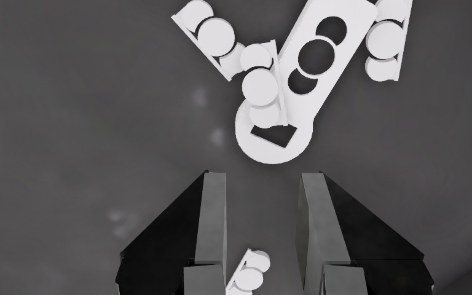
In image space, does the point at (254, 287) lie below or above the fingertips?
below
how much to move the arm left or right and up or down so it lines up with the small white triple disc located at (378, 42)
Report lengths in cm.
3.4 cm to the right, 4.4 cm up
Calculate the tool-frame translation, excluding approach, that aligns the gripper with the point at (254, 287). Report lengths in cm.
0.1 cm to the left, 5.1 cm down
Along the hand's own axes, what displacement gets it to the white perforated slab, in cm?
0.2 cm to the left, 1.2 cm up, 2.0 cm forward
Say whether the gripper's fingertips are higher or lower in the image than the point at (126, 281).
higher
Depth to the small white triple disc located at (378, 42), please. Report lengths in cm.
~13.7 cm
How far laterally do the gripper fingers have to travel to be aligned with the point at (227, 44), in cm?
1.0 cm to the left
